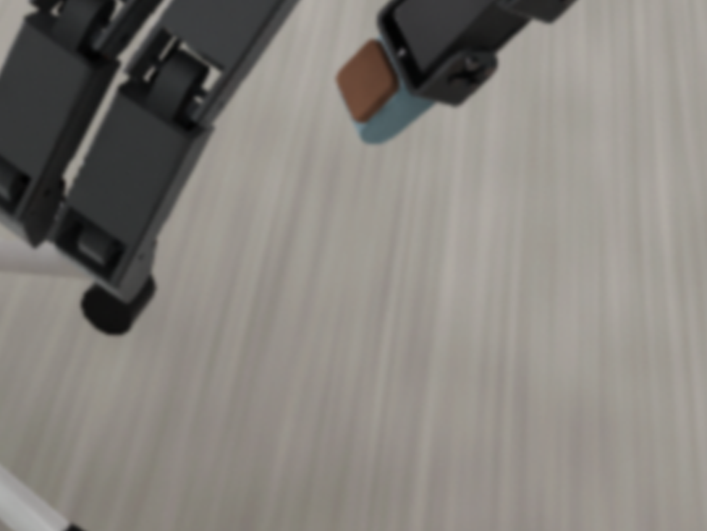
1. Pixel [22, 163] — depth?
[A] 0.718 meters
[B] 0.196 meters
[C] 0.376 meters
C
2. Which would the camera see as farther away: pixel [488, 64] or pixel [192, 160]?
[A] pixel [192, 160]
[B] pixel [488, 64]
B
3. how far away is pixel [45, 270] from the camera in this shot
[A] 0.950 meters
[B] 4.705 meters
[C] 1.619 meters
[D] 2.760 meters
C
4. depth from camera for pixel [82, 121]
[A] 0.209 meters
[B] 0.117 meters
[C] 0.375 meters
[D] 0.065 meters
C
5. How far away does pixel [470, 11] sit from the point where this was shot?
[A] 0.295 meters
[B] 0.438 meters
B
6. Let me know the depth of pixel [205, 24].
[A] 0.088 meters
[B] 0.705 meters
[C] 0.353 meters
[D] 0.177 meters
C
